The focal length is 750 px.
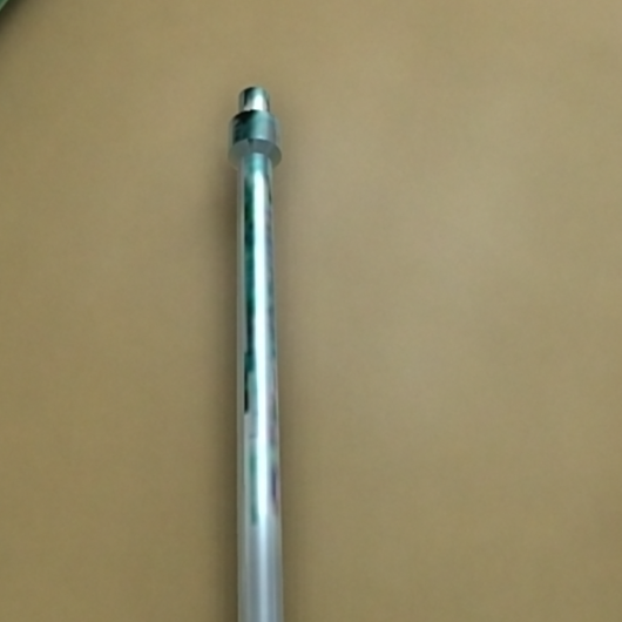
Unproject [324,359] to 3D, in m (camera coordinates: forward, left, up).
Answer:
(0.137, -0.002, -0.009)

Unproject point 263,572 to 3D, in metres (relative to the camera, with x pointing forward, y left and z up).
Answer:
(0.099, 0.006, -0.036)

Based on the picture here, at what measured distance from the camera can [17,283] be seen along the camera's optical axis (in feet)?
0.457

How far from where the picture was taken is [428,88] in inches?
6.85

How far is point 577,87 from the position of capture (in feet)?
0.594

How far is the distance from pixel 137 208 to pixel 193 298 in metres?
0.025

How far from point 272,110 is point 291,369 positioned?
6.4 cm

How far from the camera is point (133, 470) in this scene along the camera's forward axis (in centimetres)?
12.3

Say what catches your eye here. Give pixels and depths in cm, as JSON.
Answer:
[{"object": "thin silver bar", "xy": [258, 297], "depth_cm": 12.2}]

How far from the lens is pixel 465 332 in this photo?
14.2cm

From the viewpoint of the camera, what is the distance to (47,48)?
0.566 feet

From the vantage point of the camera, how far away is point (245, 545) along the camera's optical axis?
101 mm

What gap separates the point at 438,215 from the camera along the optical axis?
155 millimetres
